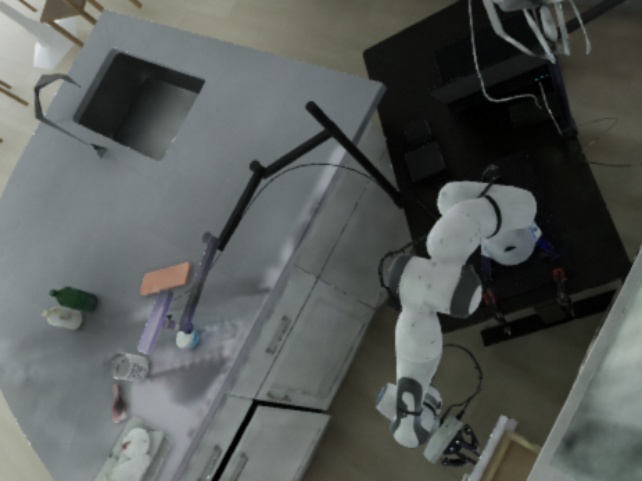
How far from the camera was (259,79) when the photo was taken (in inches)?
92.28

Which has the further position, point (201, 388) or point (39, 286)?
point (39, 286)

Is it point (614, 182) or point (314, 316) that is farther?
point (614, 182)

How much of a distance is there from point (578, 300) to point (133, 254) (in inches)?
71.21

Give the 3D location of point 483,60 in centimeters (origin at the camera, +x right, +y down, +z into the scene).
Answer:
(55.9, -62.1, 206.1)

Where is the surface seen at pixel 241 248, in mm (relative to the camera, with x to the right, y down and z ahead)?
(-281, 30, 2124)

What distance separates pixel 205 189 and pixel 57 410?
3.378 ft

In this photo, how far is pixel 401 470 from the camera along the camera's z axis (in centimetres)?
254.7

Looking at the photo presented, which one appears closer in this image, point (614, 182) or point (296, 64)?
point (296, 64)

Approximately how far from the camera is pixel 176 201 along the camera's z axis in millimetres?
2351

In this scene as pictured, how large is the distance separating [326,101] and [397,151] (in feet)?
1.03

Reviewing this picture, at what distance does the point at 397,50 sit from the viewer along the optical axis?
2332 mm

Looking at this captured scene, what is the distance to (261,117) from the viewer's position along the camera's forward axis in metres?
2.28

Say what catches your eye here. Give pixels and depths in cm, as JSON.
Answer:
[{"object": "dark green bottle", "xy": [85, 304], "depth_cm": 232.9}, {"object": "orange rectangular slab", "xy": [158, 280], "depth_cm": 224.8}]

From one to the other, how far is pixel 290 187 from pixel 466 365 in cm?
112.7

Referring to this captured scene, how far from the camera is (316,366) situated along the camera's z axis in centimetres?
246.7

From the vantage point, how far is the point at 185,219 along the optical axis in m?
2.30

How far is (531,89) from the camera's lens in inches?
78.96
